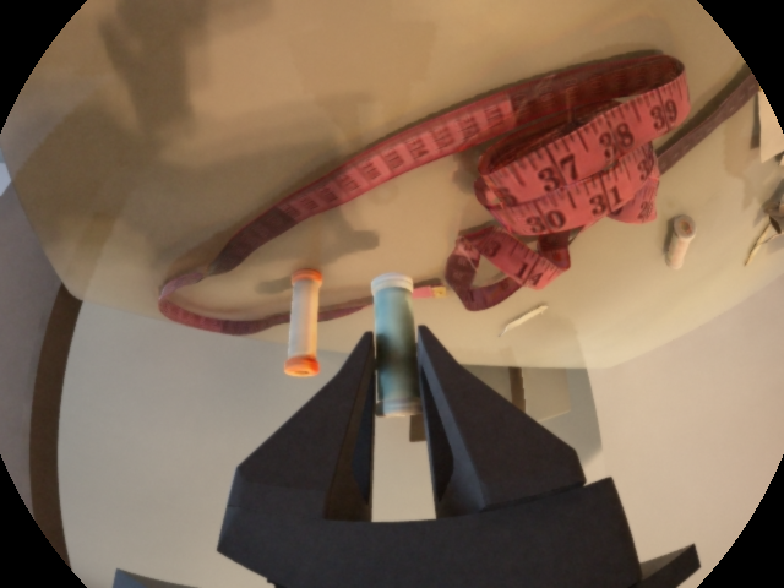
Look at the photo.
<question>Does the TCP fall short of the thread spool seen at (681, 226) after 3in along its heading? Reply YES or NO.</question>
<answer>NO</answer>
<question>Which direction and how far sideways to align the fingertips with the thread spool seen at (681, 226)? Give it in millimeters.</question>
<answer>right: 207mm</answer>
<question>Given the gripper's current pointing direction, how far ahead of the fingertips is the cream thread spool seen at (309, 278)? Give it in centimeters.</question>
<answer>5.3cm</answer>
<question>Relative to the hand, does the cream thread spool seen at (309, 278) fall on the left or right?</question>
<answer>left</answer>
